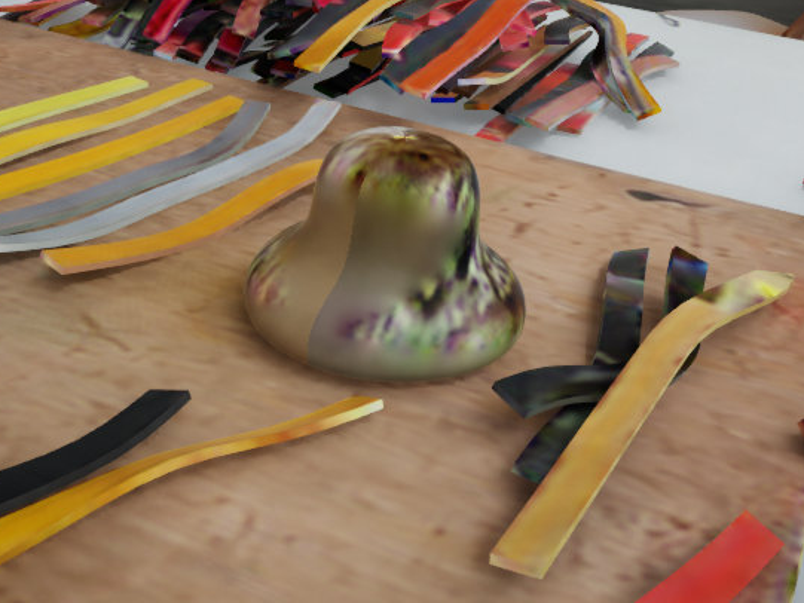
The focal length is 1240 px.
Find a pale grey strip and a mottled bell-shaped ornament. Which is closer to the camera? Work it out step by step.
Pale grey strip: at (299, 131), depth ≈ 38.8 cm
Mottled bell-shaped ornament: at (344, 279), depth ≈ 26.1 cm
Compare the depths: 26.1 < 38.8
Closer to the camera: mottled bell-shaped ornament
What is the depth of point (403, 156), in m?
0.26
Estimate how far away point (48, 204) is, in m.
0.33
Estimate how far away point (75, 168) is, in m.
0.35
